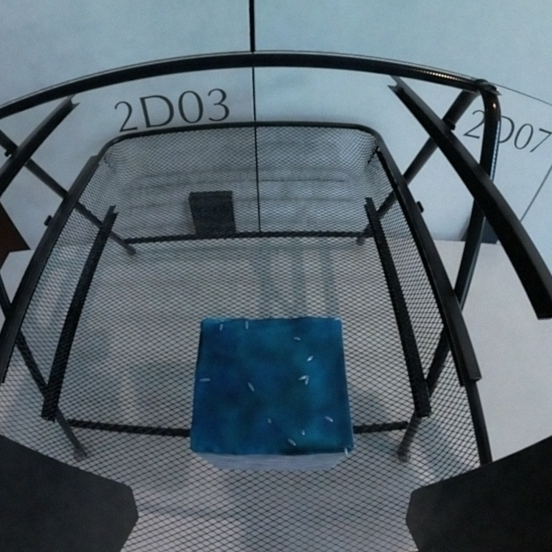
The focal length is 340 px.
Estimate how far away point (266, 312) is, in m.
0.342
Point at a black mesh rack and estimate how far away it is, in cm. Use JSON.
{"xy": [496, 210], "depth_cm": 12.8}
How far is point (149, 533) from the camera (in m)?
0.219
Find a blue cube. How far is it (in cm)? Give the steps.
Position in the image: (248, 378)
Edge pixels: (193, 394), (348, 391)
Size in the image = √((348 - 193)² + (394 - 391)²) = 155 px
Real size ≈ 5.7 cm
Depth = focal length × real size / size in the image = 340 × 5.7 / 155 = 12.5 cm
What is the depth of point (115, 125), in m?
0.289
